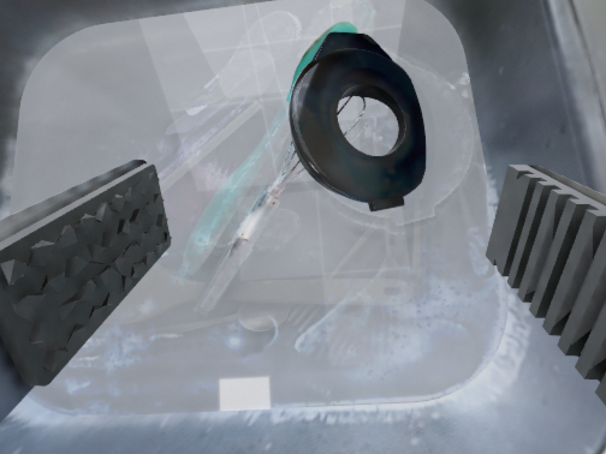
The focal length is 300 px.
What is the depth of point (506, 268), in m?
0.07
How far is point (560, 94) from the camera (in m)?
0.16
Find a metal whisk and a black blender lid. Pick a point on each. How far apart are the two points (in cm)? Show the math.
Metal whisk: at (259, 207), depth ~ 23.6 cm
Black blender lid: at (370, 178), depth ~ 21.2 cm
Offset across the image ~ 8.6 cm
Depth offset = 23.6 - 21.2 = 2.4 cm
Total distance = sqrt(offset across the image**2 + depth offset**2) = sqrt(8.6**2 + 2.4**2) = 8.9 cm
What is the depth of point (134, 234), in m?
0.06
